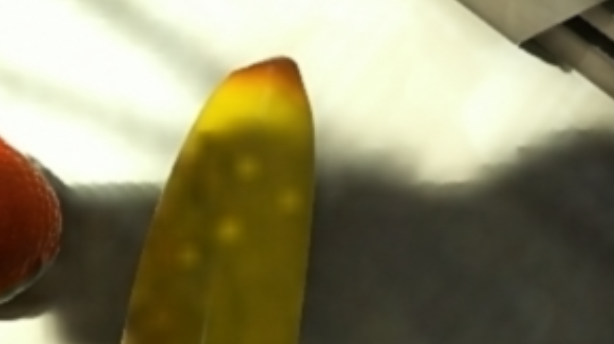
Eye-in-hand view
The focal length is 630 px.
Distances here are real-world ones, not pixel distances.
Distance between the spot at pixel (5, 56) and the spot at pixel (28, 200) please
2.2 inches

how far away is the spot at pixel (151, 209) from the camera in this shot
6.7 inches

depth from camera for the spot at pixel (547, 153)
7.6 inches

Order the spot at pixel (28, 200) and the spot at pixel (345, 315) by distance to the camera: which is closest?
the spot at pixel (28, 200)

